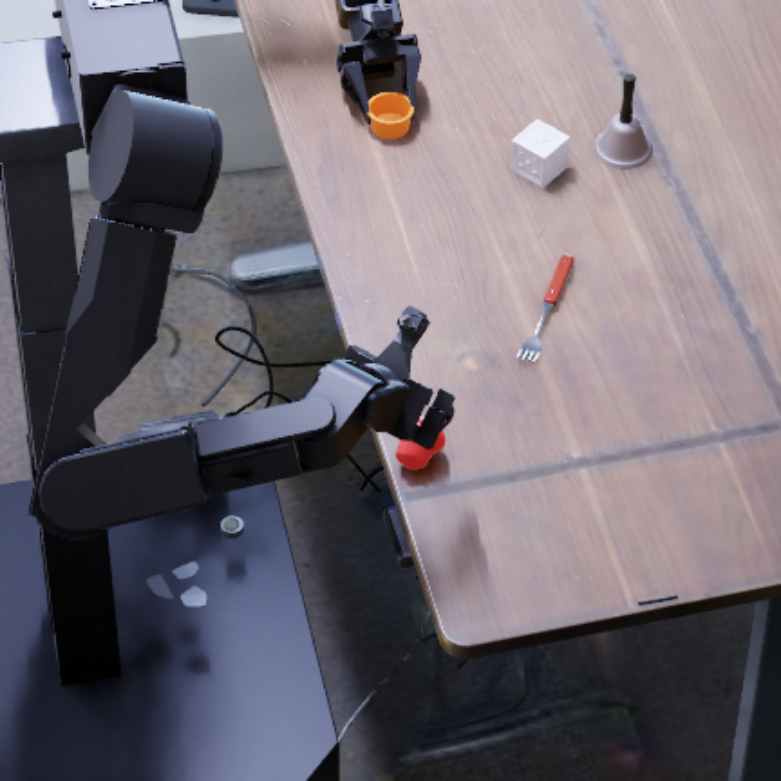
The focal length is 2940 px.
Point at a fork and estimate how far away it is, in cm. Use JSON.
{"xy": [568, 261], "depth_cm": 366.1}
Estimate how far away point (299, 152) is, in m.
3.770
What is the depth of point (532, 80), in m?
3.903
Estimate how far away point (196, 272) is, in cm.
481.9
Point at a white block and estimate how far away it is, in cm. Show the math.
Position in the image: (534, 156)
Opposite edges: (525, 178), (554, 128)
Apparent span = √((554 − 525)² + (178 − 128)²) = 58 px
Real span ≈ 7.4 cm
Depth = focal length × real span ÷ apparent span = 2940 × 7.4 ÷ 58 = 375.1 cm
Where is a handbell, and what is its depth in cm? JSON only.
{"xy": [633, 147], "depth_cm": 379.3}
